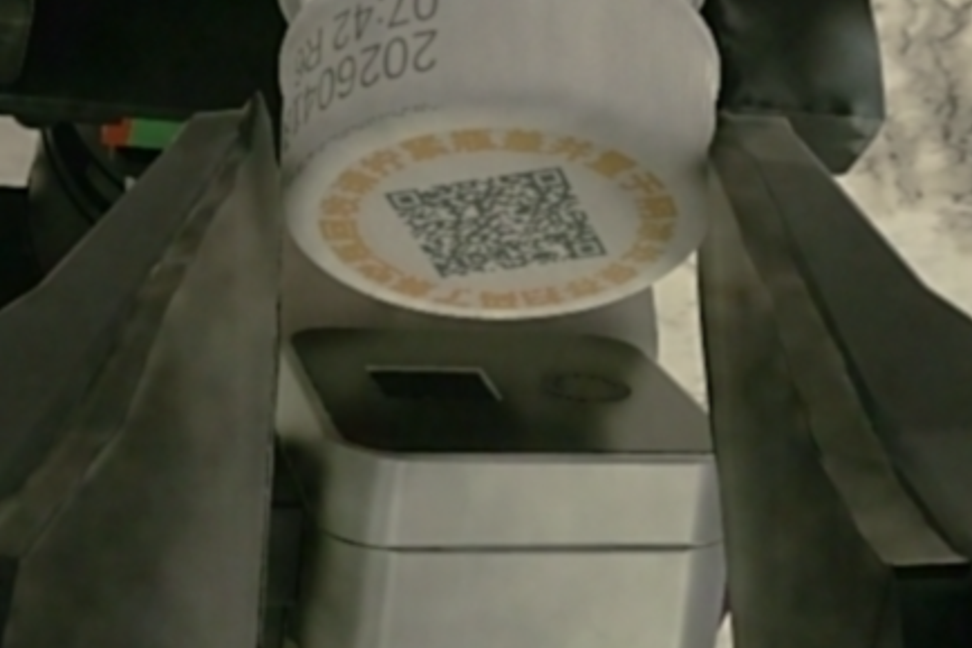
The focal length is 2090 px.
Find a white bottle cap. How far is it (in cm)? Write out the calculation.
Pixel: (489, 59)
Edge pixels: (282, 128), (713, 128)
Size in pixels = 713 - 282 = 431 px
Actual size ~ 2.8 cm
Depth = focal length * actual size / size in pixels = 2090 * 2.8 / 431 = 13.6 cm
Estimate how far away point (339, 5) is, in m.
0.137
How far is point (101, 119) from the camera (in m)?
0.220
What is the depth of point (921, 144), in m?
0.512
